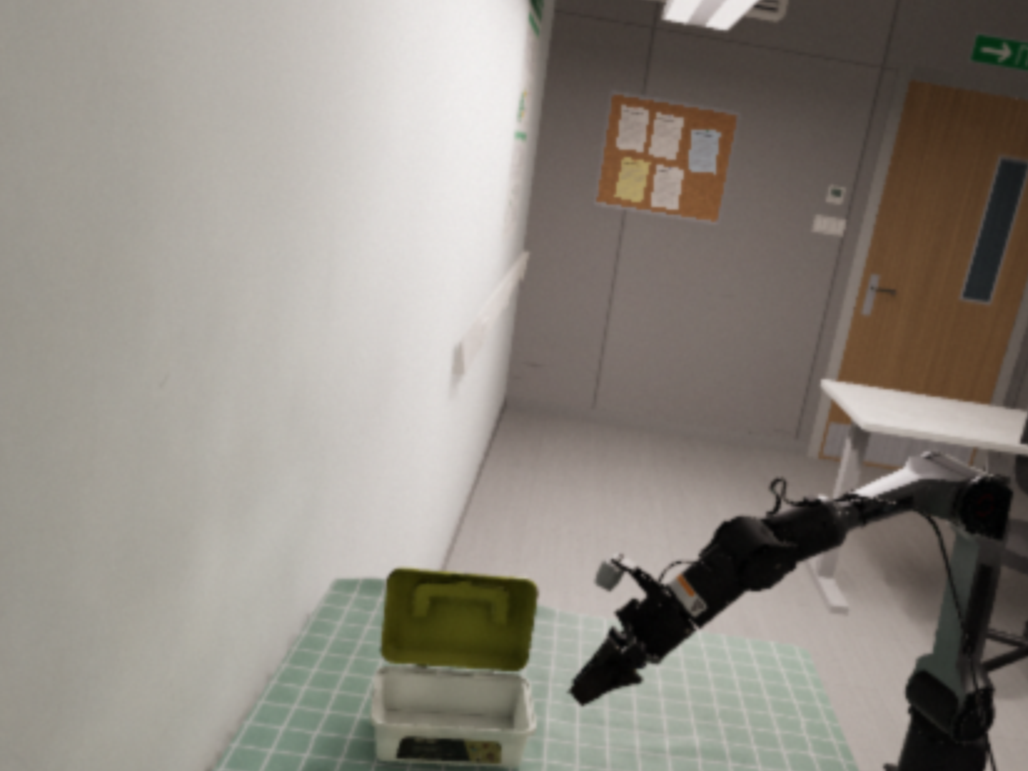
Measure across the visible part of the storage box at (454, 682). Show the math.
Real size ≈ 23.1 cm
Edge pixels: (450, 763), (460, 571)
Size in pixels = √((460 - 450)² + (763 - 571)²) = 192 px
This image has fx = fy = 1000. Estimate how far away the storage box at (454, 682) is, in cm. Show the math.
Distance = focal length × real size / size in pixels = 1000 × 23.1 / 192 = 120.3 cm
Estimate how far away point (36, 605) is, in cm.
67.6
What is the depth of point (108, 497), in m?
0.76
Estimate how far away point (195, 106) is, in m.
0.82
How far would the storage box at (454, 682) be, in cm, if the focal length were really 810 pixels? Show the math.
Distance = focal length × real size / size in pixels = 810 × 23.1 / 192 = 97.5 cm
